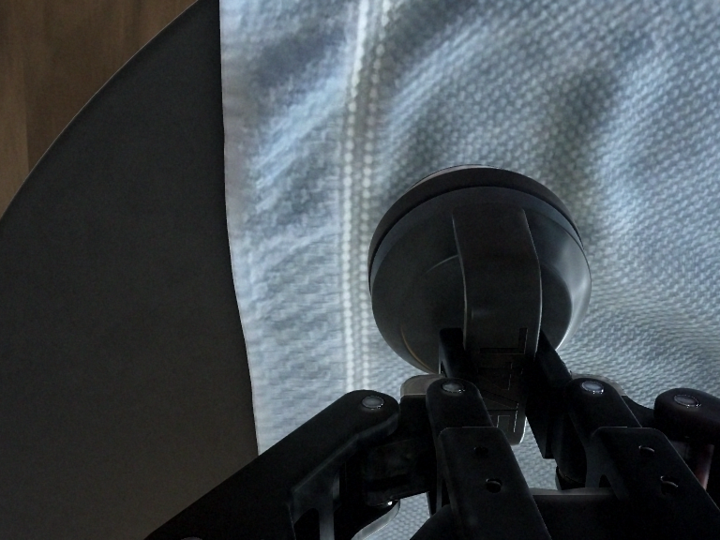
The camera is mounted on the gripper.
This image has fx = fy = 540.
Looking through the camera, pixel (x=187, y=209) is about 25.9 centimeters away.
The distance between the camera and pixel (x=457, y=184) comes out to 17.4 centimeters.
Relative to the camera, pixel (x=487, y=358) sits at a depth of 14.3 centimeters.
Ranking pixel (x=232, y=78) and pixel (x=123, y=201) by depth, the farther comes out as pixel (x=123, y=201).
Seen from the camera, pixel (x=273, y=530) lies at a depth of 8.1 centimeters.
From the viewpoint of this photo, pixel (x=539, y=442) is 13.6 centimeters away.
